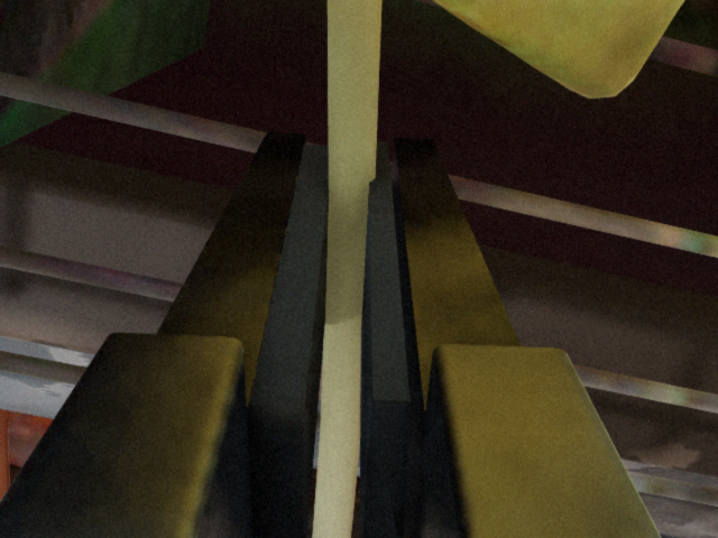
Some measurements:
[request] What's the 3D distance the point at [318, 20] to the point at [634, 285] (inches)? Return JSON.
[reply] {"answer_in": 6.7}
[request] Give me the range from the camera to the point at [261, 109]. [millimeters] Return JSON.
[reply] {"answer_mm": 181}
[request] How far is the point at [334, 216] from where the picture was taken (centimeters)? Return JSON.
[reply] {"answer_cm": 6.4}
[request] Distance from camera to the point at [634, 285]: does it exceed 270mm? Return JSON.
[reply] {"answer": false}
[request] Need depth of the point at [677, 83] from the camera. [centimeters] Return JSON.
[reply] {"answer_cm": 25.6}
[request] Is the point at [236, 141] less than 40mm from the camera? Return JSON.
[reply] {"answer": false}
